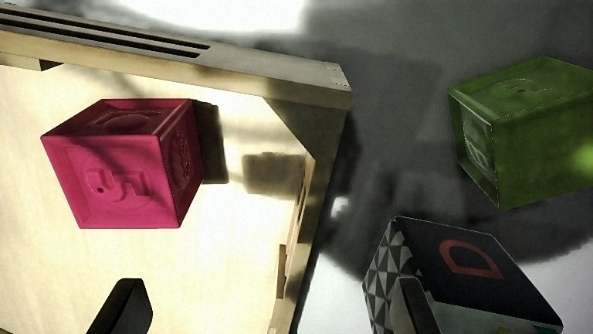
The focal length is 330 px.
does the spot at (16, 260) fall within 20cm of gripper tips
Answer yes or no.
no
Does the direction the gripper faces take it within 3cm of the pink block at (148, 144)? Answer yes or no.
no
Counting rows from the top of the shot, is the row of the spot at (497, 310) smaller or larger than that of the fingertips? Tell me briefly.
The row number is larger for the spot at (497, 310).
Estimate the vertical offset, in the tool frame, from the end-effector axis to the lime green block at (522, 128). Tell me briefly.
Jog 3.6cm up.
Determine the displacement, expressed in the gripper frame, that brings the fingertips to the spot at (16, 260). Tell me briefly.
The gripper should go 21.1cm left, 9.6cm down and 9.6cm forward.
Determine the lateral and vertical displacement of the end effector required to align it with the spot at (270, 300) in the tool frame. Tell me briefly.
Shift 1.3cm left and 14.2cm down.
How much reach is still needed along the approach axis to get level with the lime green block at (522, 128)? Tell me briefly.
That'd be 5.0cm.
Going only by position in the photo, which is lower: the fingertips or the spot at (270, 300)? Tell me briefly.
The spot at (270, 300) is lower in the photo.
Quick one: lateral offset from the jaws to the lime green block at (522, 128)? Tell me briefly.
Probably 11.4cm right.
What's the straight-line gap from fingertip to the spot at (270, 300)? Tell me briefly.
It measures 17.1cm.
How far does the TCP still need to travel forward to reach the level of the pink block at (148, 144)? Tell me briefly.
Estimated 4.5cm.
